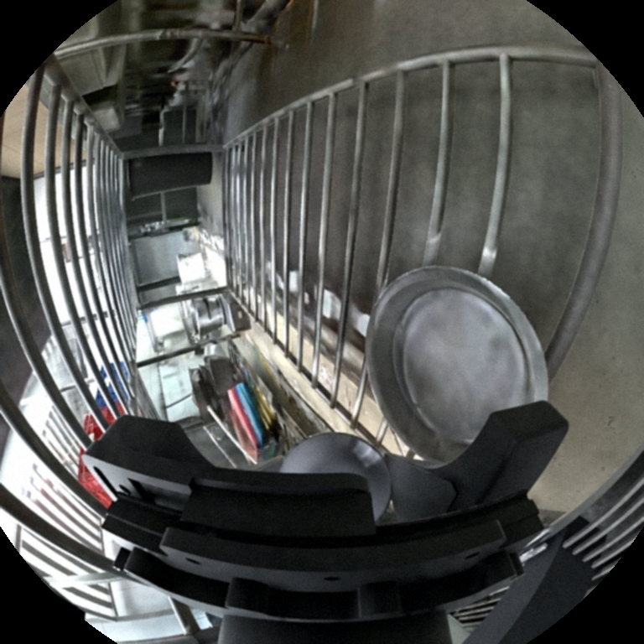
The shiny metal containers at (206, 321) is farther from the camera than the spot at (157, 442) by 1.309 m.
From the viewpoint of this photo, the spot at (68, 281) is 0.249 m away.
distance from the shiny metal containers at (206, 321) to the spot at (217, 325) is roughly 0.089 m
Measured in 3D, the distance from the blue cutting board at (243, 403) to the spot at (223, 421) is 0.356 m.
Of the two, the blue cutting board at (243, 403) and the spot at (223, 421), the one nearest the camera is the blue cutting board at (243, 403).
The camera sees the spot at (304, 444) at a depth of 0.141 m.
